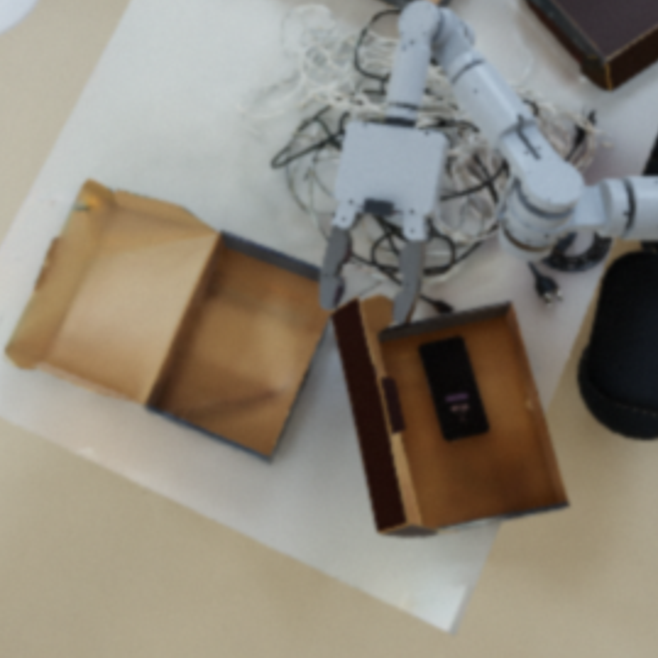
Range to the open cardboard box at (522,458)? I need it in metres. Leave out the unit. 2.02
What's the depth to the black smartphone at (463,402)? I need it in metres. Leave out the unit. 2.03
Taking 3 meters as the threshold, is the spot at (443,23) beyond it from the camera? No
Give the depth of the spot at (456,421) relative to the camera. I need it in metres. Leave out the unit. 2.02
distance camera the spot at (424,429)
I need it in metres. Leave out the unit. 2.03
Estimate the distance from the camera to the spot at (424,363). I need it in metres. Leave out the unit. 2.04
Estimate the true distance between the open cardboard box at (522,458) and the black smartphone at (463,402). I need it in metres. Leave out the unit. 0.13
